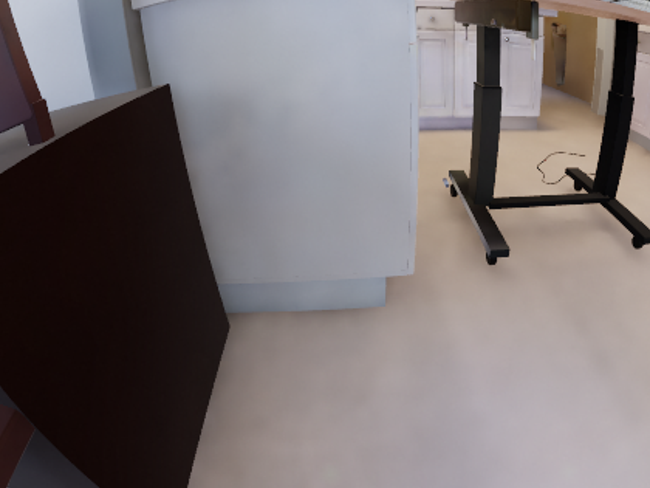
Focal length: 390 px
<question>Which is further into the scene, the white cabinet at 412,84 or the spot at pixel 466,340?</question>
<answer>the spot at pixel 466,340</answer>
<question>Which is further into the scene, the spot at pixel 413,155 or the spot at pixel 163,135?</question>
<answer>the spot at pixel 413,155</answer>
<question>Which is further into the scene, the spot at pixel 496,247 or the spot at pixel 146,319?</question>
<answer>the spot at pixel 496,247</answer>
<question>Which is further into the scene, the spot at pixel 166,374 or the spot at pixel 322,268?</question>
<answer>the spot at pixel 322,268</answer>
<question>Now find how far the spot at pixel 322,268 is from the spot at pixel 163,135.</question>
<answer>approx. 538 mm</answer>
